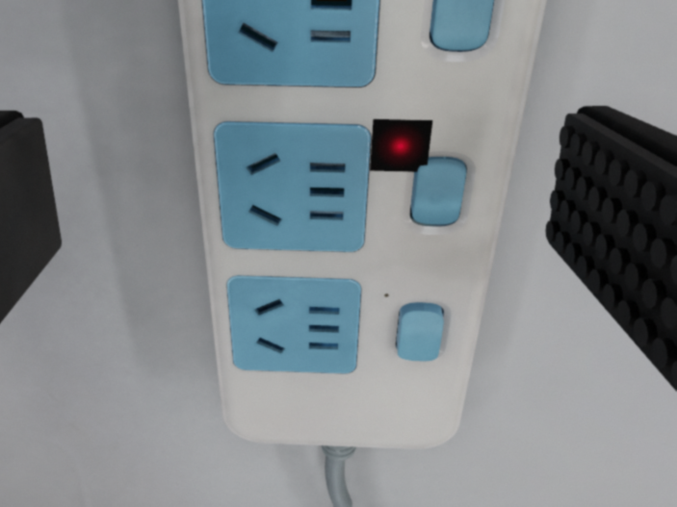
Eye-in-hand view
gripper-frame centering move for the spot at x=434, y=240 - 3.1 centimetres to the right, 3.1 centimetres down
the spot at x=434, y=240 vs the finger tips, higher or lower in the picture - lower
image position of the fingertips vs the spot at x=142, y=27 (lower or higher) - lower
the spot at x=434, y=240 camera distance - 15.5 centimetres
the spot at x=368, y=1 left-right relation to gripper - right
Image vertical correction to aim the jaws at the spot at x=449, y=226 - down
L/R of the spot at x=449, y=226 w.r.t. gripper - right
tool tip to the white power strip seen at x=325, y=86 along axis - 3.0 centimetres
